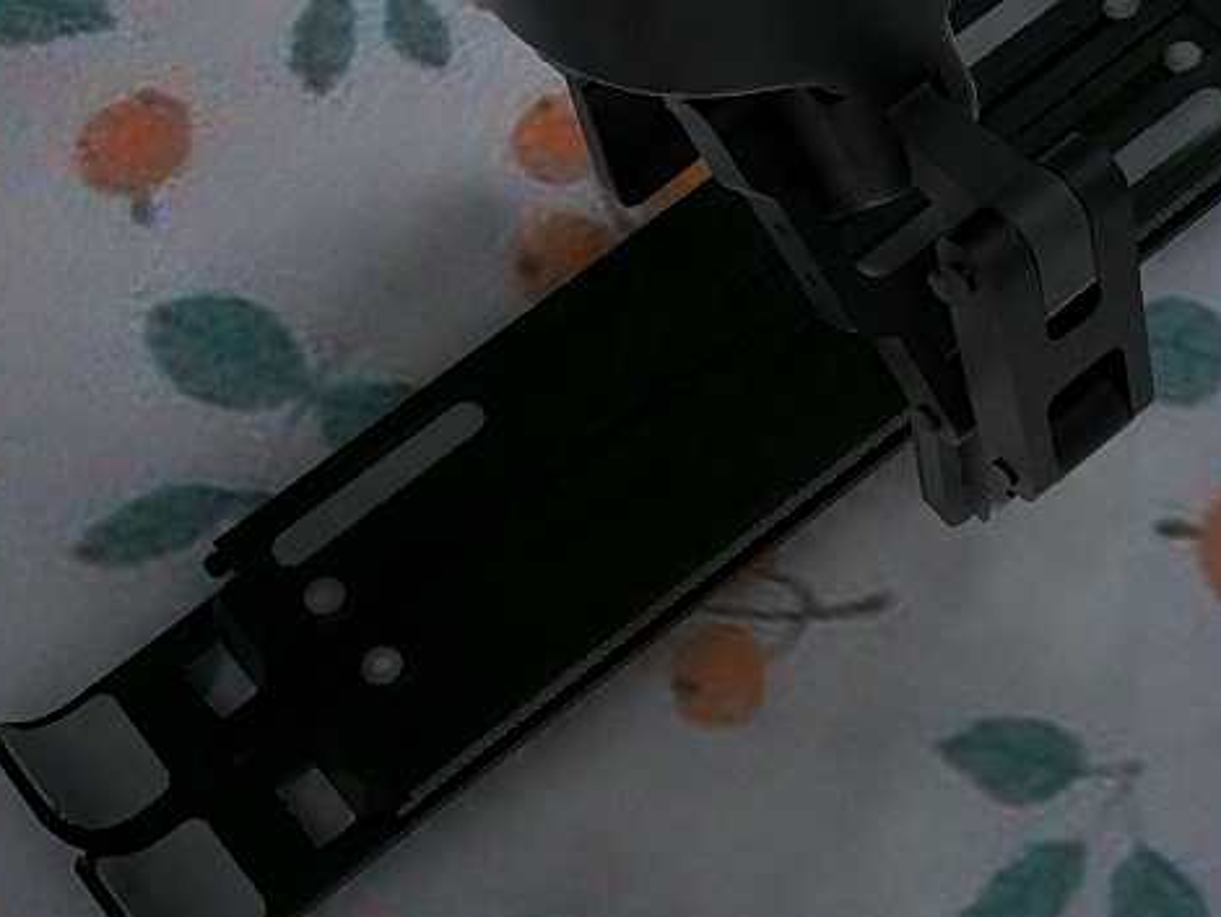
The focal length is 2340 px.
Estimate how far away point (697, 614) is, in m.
0.428
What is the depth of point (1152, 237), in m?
0.445
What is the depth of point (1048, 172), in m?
0.309
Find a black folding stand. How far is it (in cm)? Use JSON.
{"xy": [375, 627], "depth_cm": 41.5}
